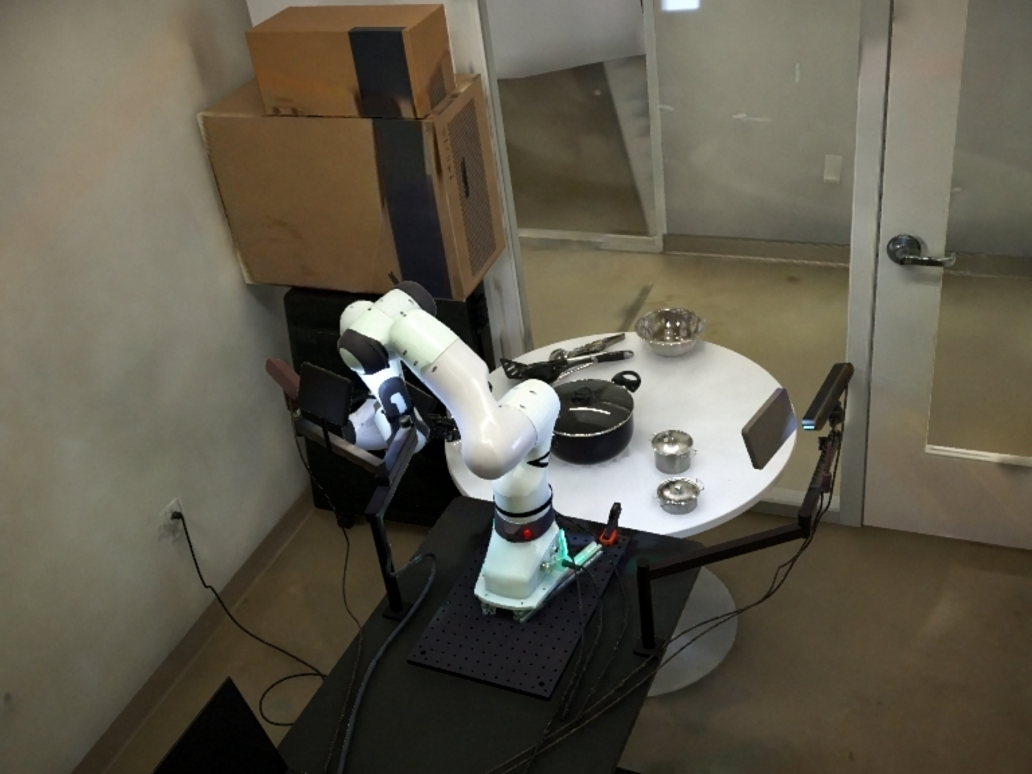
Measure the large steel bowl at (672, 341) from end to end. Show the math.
Physical size ~ 18.5 cm
Endpoints: (635, 332), (702, 332)
Size in pixels = 702 - 635 = 67 px
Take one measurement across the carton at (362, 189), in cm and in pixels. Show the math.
Physical size ~ 80.5 cm
Endpoints: (219, 192), (496, 187)
Size in pixels = sqrt((496 - 219)**2 + (192 - 187)**2) = 277 px
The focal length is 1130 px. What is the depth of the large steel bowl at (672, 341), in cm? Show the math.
Distance = focal length * physical size / size in pixels = 1130 * 18.5 / 67 = 312.0 cm
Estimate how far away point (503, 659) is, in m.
2.185
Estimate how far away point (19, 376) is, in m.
2.712
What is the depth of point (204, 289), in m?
3.319
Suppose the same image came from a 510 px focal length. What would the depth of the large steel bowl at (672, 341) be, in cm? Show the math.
Distance = focal length * physical size / size in pixels = 510 * 18.5 / 67 = 140.8 cm
